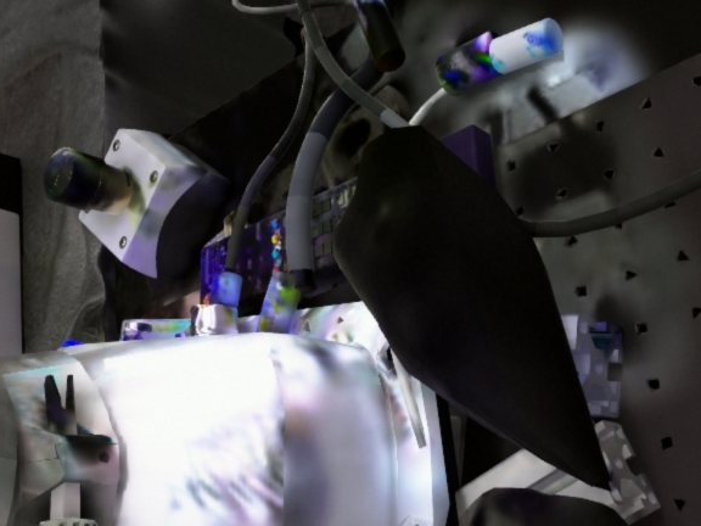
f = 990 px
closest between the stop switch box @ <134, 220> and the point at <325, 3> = The stop switch box @ <134, 220>
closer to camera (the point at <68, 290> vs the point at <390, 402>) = The point at <390, 402>
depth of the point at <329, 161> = 59.6 centimetres
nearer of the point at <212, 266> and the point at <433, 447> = The point at <433, 447>
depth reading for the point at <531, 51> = 50.7 centimetres
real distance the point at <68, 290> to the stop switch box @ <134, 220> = 17.6 centimetres
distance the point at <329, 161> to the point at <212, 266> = 9.8 centimetres
